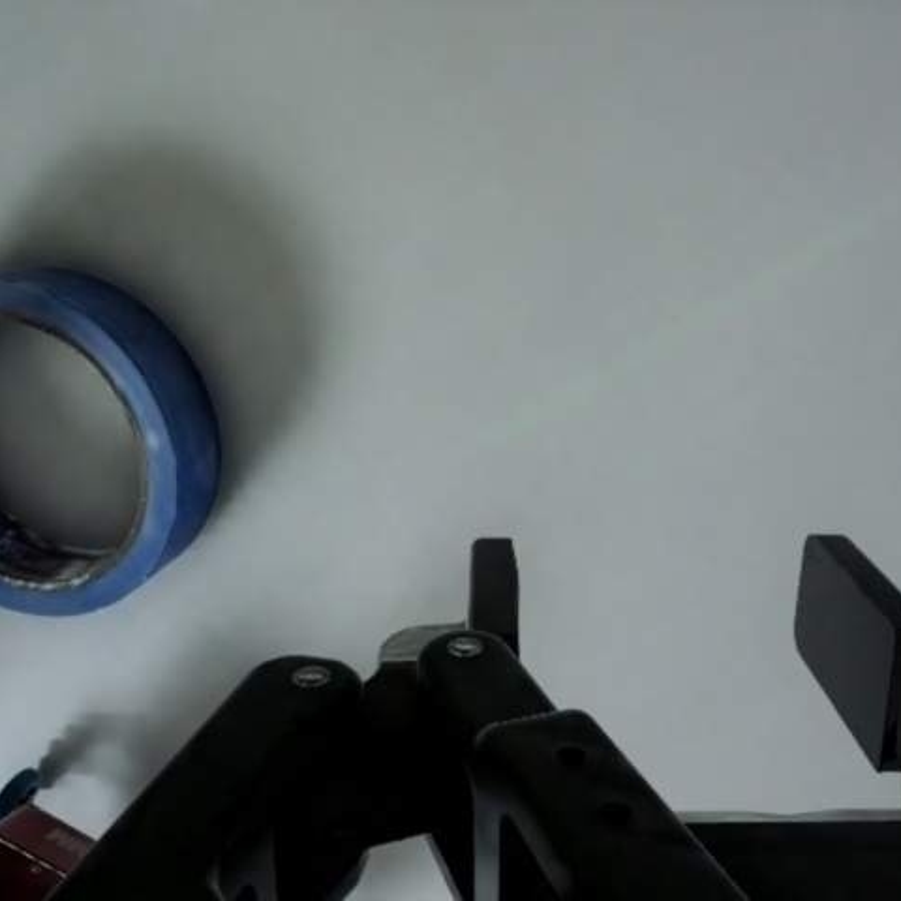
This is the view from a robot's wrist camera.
| the spot at <731, 76> offset from the gripper tips along pointing direction | 8.1 cm |
| the blue tape roll seen at <147, 398> forward offset from fingertips along the tool axis | 8.9 cm |
| the blue tape roll seen at <147, 398> side-to-side offset from the jaws | 11.5 cm to the left |
